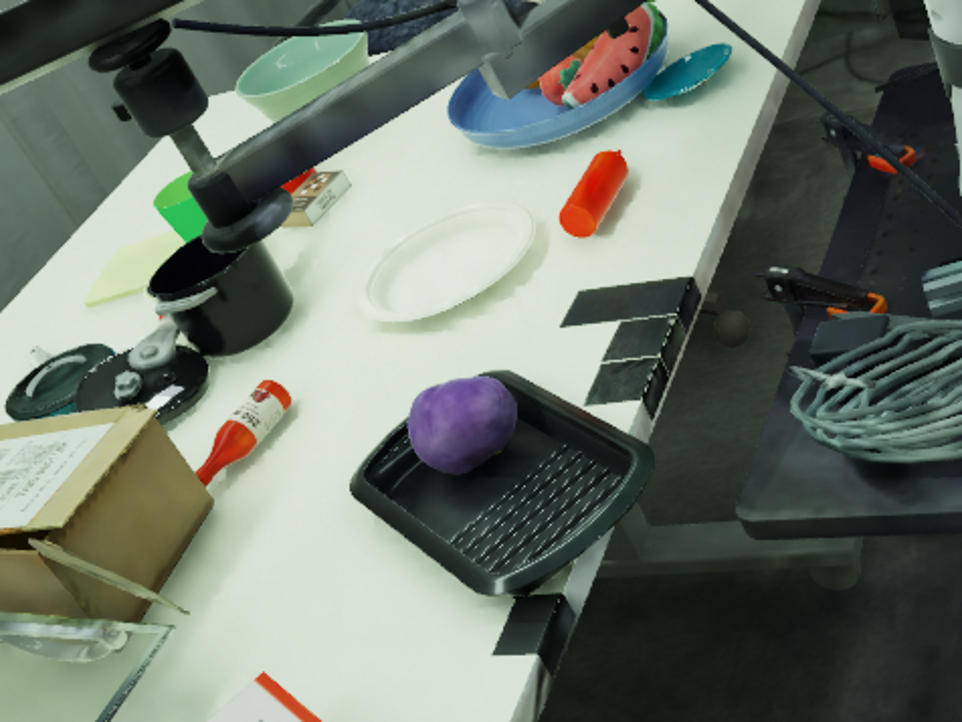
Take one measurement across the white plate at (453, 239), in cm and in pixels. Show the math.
True size ≈ 17.7 cm
Edge pixels: (357, 305), (533, 218)
Size in the image = √((533 − 357)² + (305 − 218)²) = 196 px
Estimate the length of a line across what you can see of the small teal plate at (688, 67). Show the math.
True size ≈ 9.6 cm
Edge pixels: (644, 95), (731, 51)
Size in the image = √((731 − 644)² + (95 − 51)²) = 97 px
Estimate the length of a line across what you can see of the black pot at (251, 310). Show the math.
True size ≈ 11.2 cm
Edge pixels: (183, 333), (268, 247)
Size in the image = √((268 − 183)² + (333 − 247)²) = 121 px
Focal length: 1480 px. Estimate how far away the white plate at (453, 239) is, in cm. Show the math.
Distance from the camera = focal length × true size ÷ size in the image = 1480 × 17.7 ÷ 196 = 133.7 cm
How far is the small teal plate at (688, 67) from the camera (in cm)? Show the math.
Distance from the camera = focal length × true size ÷ size in the image = 1480 × 9.6 ÷ 97 = 146.5 cm
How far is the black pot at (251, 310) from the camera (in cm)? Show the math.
Distance from the camera = focal length × true size ÷ size in the image = 1480 × 11.2 ÷ 121 = 137.0 cm
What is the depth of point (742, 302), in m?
2.56
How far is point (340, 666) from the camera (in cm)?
98.1
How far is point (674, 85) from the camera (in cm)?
146.9
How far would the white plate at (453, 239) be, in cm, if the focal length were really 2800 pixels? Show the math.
Distance from the camera = focal length × true size ÷ size in the image = 2800 × 17.7 ÷ 196 = 252.9 cm
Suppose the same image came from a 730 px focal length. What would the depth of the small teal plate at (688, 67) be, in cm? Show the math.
Distance from the camera = focal length × true size ÷ size in the image = 730 × 9.6 ÷ 97 = 72.2 cm
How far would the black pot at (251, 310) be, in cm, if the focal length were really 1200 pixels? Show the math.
Distance from the camera = focal length × true size ÷ size in the image = 1200 × 11.2 ÷ 121 = 111.1 cm
